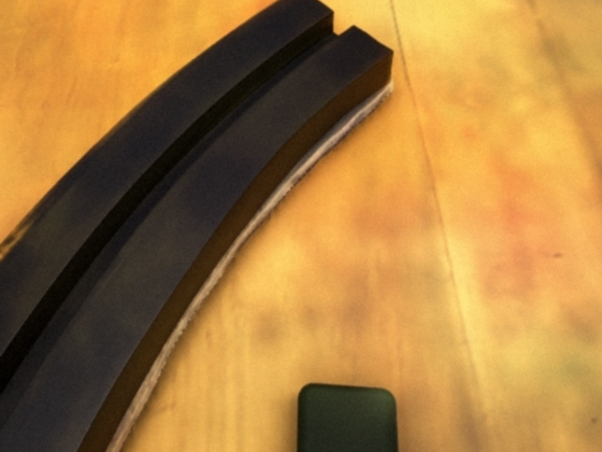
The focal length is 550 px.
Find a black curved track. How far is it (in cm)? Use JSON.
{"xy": [88, 351], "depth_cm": 17.3}
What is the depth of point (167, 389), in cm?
19.8
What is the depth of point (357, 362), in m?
0.205
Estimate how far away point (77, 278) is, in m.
0.198
